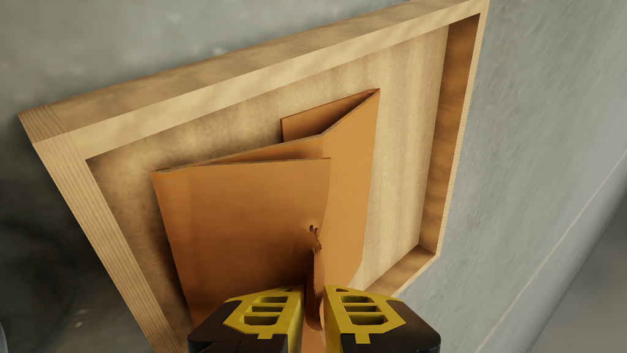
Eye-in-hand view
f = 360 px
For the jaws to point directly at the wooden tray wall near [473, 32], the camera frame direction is up.
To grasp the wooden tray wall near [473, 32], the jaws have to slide right.
